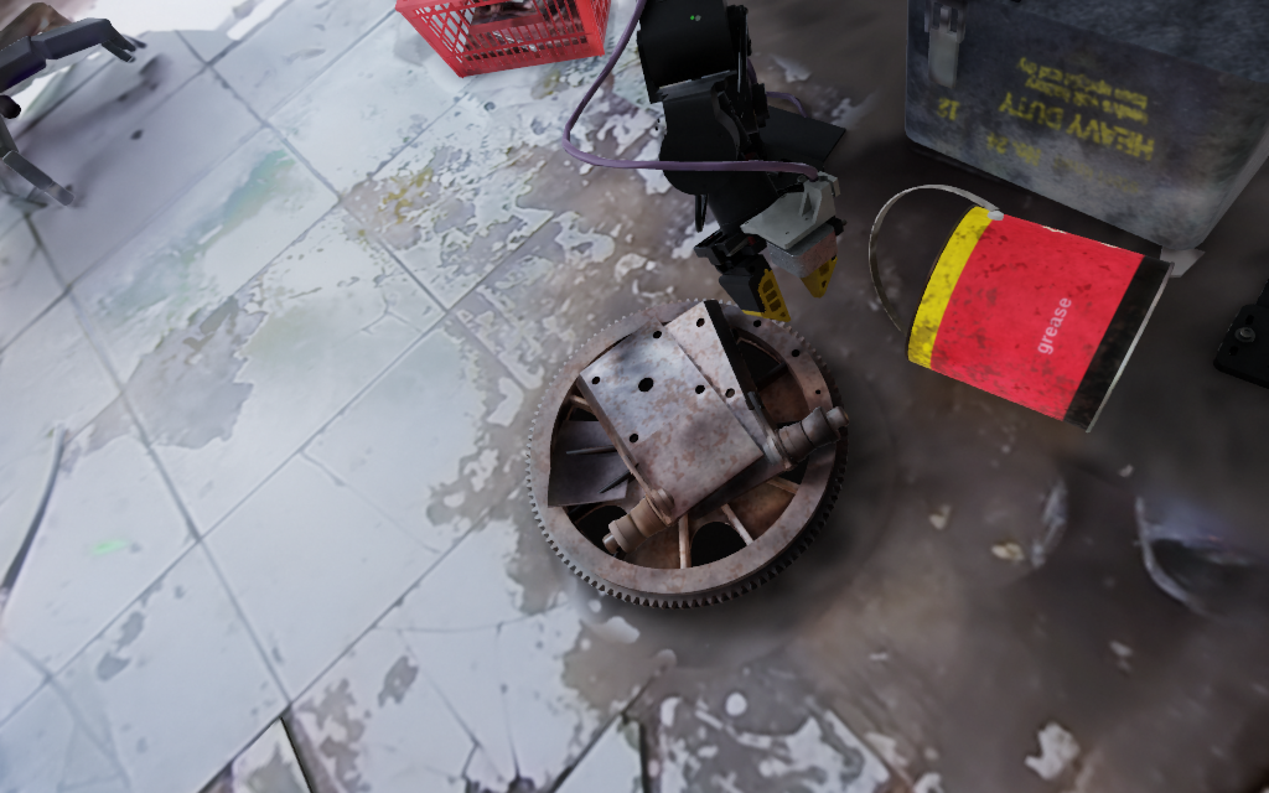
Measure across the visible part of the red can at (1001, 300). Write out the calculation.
Real size ≈ 14.3 cm
Edge pixels: (969, 383), (1032, 223)
Size in pixels = √((1032 - 969)² + (383 - 223)²) = 172 px
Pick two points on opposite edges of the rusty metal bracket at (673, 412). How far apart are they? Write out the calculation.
Real size ≈ 10.9 cm
Edge pixels: (619, 454), (710, 385)
Size in pixels = √((710 - 619)² + (454 - 385)²) = 114 px
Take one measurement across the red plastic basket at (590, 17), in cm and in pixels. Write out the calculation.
Real size ≈ 25.4 cm
Edge pixels: (423, 39), (604, 39)
Size in pixels = 604 - 423 = 181 px
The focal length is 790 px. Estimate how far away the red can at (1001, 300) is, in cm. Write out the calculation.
Distance = focal length · real size / size in pixels = 790 · 14.3 / 172 = 65.7 cm
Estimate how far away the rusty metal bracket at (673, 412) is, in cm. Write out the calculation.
Distance = focal length · real size / size in pixels = 790 · 10.9 / 114 = 75.5 cm
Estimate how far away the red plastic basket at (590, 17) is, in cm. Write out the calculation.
Distance = focal length · real size / size in pixels = 790 · 25.4 / 181 = 110.9 cm
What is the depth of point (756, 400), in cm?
72.7
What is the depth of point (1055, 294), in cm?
62.2
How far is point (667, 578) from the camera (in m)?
0.715
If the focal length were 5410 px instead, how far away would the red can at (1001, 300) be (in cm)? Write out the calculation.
Distance = focal length · real size / size in pixels = 5410 · 14.3 / 172 = 449.8 cm
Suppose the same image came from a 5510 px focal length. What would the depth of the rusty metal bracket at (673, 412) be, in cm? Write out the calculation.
Distance = focal length · real size / size in pixels = 5510 · 10.9 / 114 = 526.8 cm
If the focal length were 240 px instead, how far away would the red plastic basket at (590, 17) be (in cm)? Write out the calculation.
Distance = focal length · real size / size in pixels = 240 · 25.4 / 181 = 33.7 cm
